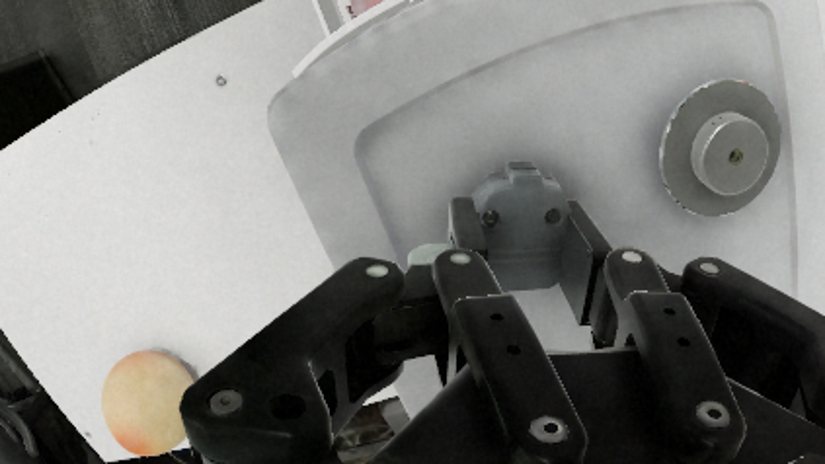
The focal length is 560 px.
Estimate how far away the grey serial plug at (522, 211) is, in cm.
16.8
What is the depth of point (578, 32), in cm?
15.0
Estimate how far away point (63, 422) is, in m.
1.263
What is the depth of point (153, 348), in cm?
39.0
